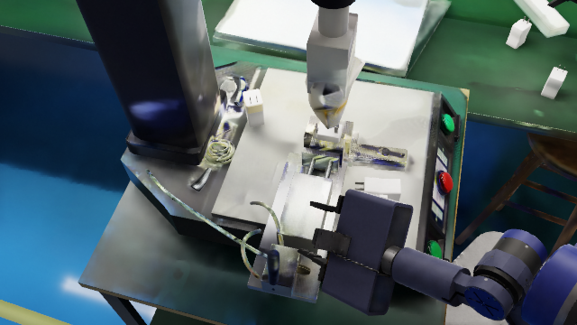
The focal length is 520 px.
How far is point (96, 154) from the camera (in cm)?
223.5
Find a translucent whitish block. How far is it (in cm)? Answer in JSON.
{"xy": [331, 39], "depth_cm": 74.8}
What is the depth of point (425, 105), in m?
1.07
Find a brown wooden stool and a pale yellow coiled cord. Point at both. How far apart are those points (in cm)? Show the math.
Brown wooden stool: pixel (563, 159), depth ≈ 140.5 cm
Pale yellow coiled cord: pixel (211, 158), depth ≈ 100.8 cm
Difference in the image plane ≈ 89.1 cm
Depth difference = 140.5 − 100.8 = 39.7 cm
Straight-line distance = √(difference in the image plane² + depth difference²) = √(89.1² + 39.7²) = 97.5 cm
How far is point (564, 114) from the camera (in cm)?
126.1
